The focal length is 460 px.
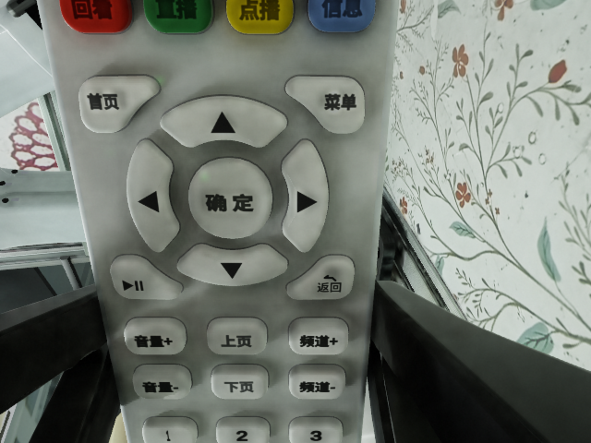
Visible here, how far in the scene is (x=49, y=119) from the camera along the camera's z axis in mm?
639

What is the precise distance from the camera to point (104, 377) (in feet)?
0.272

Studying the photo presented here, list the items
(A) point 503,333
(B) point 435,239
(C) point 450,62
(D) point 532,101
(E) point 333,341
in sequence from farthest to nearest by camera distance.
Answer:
(B) point 435,239
(C) point 450,62
(A) point 503,333
(D) point 532,101
(E) point 333,341

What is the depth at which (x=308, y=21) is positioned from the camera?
6.1cm

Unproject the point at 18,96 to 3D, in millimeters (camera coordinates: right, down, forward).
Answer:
(-176, -80, 295)

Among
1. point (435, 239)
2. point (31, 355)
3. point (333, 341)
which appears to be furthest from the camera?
point (435, 239)

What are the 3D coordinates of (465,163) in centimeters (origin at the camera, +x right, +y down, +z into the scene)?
(10.0, -3.4, 27.2)

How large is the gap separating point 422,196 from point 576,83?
15.6 cm

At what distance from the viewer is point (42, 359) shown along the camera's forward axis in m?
0.063

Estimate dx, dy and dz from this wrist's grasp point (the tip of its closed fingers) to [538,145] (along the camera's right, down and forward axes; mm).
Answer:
(120, -53, 115)

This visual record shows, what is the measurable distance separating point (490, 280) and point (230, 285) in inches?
8.56

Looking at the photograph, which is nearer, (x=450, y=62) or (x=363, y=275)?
(x=363, y=275)

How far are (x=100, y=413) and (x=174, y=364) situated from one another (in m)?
0.015

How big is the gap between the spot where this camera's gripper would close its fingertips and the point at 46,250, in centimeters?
81.4

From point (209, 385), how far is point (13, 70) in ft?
0.903

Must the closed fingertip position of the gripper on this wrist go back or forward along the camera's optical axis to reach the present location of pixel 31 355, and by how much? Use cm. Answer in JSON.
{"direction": "back", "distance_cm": 3.4}

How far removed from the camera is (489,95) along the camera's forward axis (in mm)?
243

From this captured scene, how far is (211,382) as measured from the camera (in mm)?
85

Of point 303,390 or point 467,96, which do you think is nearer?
point 303,390

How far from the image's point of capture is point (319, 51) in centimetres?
6.3

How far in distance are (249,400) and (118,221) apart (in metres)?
0.042

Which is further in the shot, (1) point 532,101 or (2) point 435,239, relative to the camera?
(2) point 435,239

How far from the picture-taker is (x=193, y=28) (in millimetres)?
60

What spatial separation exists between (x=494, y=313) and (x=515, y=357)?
22.9 centimetres

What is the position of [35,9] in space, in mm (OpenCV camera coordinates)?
(-142, -116, 253)

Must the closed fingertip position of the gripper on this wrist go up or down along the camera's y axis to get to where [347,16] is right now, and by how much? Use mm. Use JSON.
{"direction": "up", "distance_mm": 45}

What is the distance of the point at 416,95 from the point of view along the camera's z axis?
33.1 centimetres
